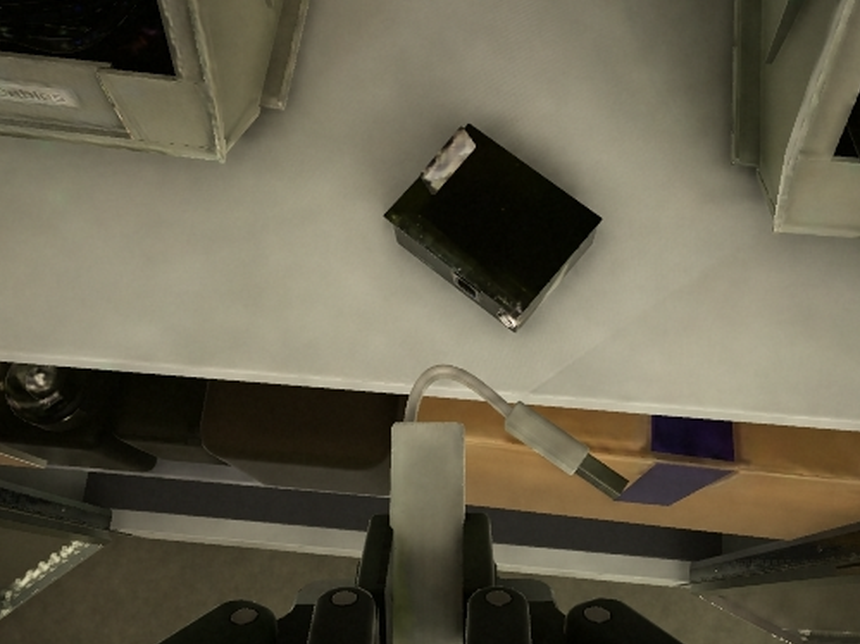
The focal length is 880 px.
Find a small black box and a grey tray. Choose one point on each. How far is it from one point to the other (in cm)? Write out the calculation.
Small black box: at (529, 224), depth ≈ 39.8 cm
Grey tray: at (226, 52), depth ≈ 39.7 cm
Offset in the image plane ≈ 15.7 cm
Depth offset = 39.8 - 39.7 = 0.1 cm
Distance = sqrt(offset in the image plane^2 + depth offset^2) = sqrt(15.7^2 + 0.1^2) = 15.7 cm
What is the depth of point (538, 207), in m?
0.400
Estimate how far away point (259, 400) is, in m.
0.649
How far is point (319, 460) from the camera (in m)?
0.647
